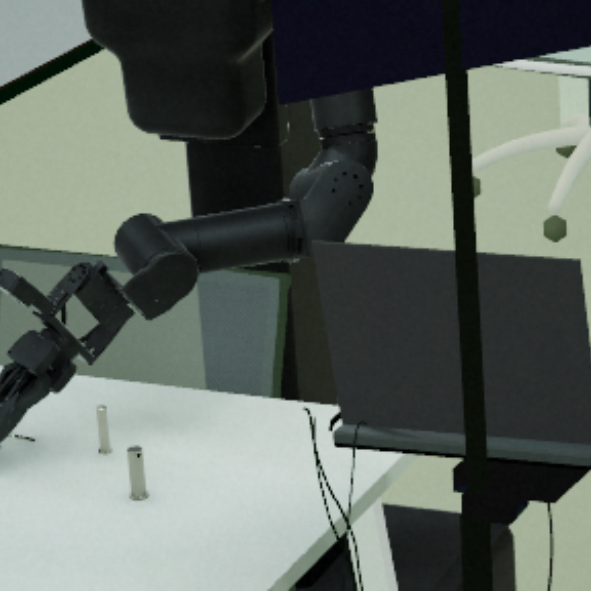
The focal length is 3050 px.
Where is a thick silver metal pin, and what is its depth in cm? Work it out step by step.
Pixel: (138, 485)
Edge pixels: (136, 445), (139, 500)
Size in the image = √((139 − 136)² + (500 − 445)²) = 55 px
Real size ≈ 7.0 cm
Depth = focal length × real size ÷ size in the image = 3050 × 7.0 ÷ 55 = 388.2 cm
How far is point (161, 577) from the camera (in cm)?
356.5
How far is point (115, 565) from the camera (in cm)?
360.4
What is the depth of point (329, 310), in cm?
342.0
